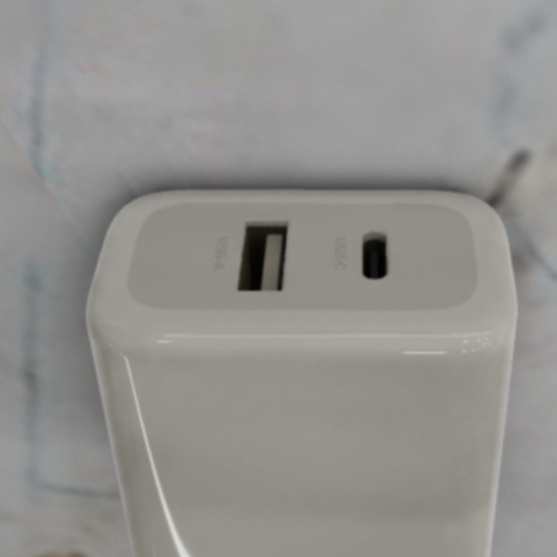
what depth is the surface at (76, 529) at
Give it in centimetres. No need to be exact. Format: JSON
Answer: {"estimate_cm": 19}
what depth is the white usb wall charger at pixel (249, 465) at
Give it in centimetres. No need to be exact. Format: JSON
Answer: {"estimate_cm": 13}
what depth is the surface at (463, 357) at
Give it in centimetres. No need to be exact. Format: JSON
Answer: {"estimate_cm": 12}
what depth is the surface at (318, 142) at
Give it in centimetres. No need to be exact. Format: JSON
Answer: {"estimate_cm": 14}
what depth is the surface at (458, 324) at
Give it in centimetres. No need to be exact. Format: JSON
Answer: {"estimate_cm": 12}
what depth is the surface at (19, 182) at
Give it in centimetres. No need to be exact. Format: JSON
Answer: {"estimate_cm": 14}
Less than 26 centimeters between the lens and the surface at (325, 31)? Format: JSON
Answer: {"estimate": true}
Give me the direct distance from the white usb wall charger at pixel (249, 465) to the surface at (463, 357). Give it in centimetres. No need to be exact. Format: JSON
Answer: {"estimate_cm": 3}
